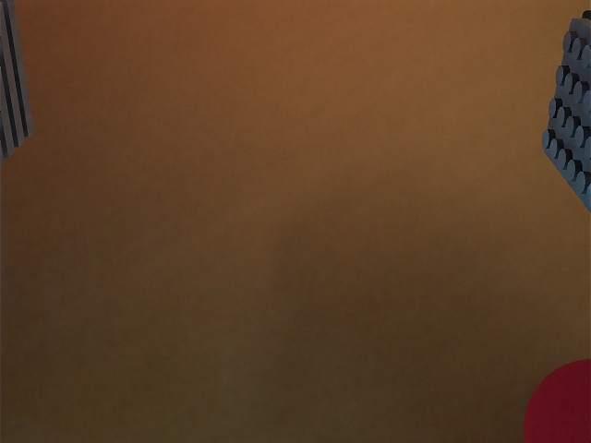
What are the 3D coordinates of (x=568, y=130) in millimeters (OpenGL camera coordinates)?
(40, 13, -101)

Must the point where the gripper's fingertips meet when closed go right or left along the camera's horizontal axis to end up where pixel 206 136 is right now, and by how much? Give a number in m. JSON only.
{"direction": "left", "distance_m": 0.034}

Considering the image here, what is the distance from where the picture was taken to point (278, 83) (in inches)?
10.89

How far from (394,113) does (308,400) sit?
0.117m

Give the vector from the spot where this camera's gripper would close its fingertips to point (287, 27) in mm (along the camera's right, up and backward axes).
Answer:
(-2, 49, -159)

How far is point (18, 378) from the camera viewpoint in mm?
265

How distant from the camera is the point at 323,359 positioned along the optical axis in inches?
10.47

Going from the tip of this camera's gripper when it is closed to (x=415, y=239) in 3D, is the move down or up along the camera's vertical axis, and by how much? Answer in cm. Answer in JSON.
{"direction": "down", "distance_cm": 3.6}

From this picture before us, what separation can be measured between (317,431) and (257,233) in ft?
0.258

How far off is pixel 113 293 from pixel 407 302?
0.114 m

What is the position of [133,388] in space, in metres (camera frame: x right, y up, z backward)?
(-0.062, -0.064, -0.265)

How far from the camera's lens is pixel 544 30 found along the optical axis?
0.916 feet

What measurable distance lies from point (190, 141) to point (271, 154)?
0.106 ft

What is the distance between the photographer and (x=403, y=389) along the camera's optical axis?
0.265 m

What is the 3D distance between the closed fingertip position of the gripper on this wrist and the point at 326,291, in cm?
15.9

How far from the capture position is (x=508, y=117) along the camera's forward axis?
10.85 inches

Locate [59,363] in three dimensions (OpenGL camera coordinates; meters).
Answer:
(-0.090, -0.054, -0.265)

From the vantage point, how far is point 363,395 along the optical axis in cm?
26.5

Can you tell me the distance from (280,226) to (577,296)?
0.118 m

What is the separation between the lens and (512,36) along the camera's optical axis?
0.279m

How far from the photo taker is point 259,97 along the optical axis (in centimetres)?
27.6

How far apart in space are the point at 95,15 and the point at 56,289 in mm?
110
